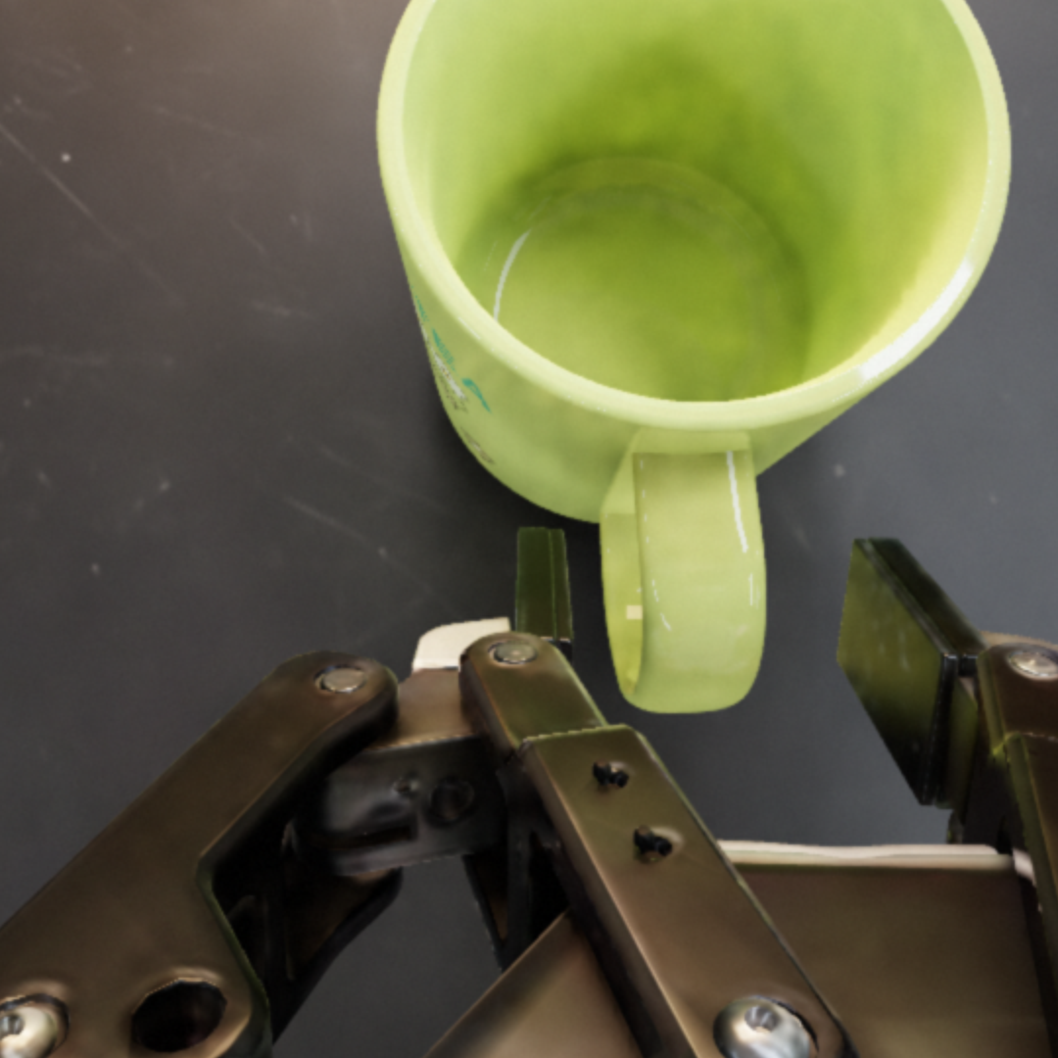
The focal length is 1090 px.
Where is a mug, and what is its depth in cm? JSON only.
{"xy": [804, 167], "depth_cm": 20.6}
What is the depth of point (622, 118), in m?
0.22
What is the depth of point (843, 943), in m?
0.08
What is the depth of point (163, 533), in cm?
22.9
